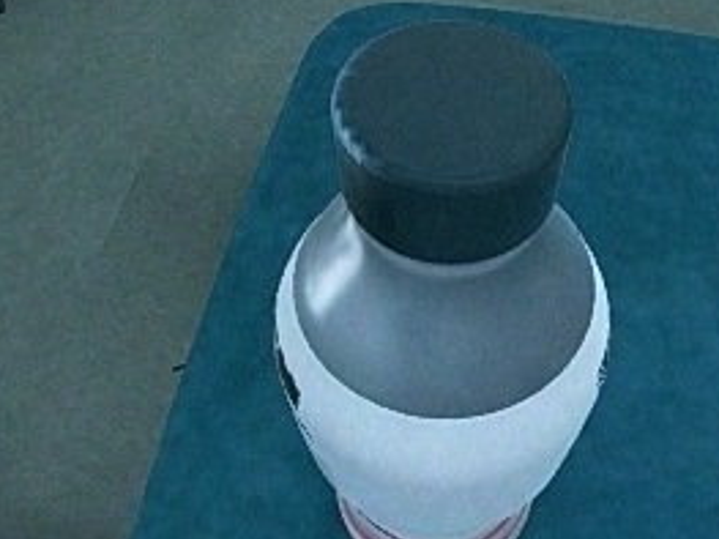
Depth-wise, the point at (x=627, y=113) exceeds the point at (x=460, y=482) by 0.246 m.
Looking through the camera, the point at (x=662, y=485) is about 0.252 m away.
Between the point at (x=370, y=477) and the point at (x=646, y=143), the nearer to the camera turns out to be the point at (x=370, y=477).
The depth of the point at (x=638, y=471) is 0.256 m.
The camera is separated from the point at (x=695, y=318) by 0.289 m.
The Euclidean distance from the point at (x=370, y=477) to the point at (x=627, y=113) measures 0.306 m.
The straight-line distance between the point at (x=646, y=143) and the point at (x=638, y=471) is 0.180 m.
